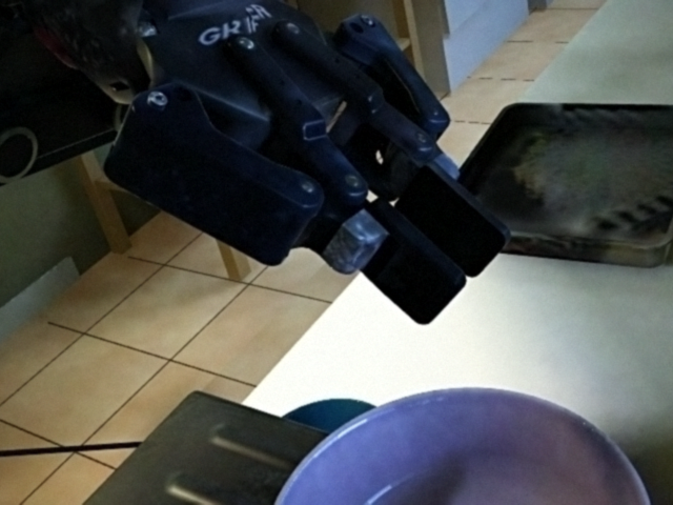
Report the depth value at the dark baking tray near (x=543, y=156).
about 40.4 inches
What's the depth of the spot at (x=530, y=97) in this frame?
about 45.9 inches
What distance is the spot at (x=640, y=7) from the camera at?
about 52.6 inches
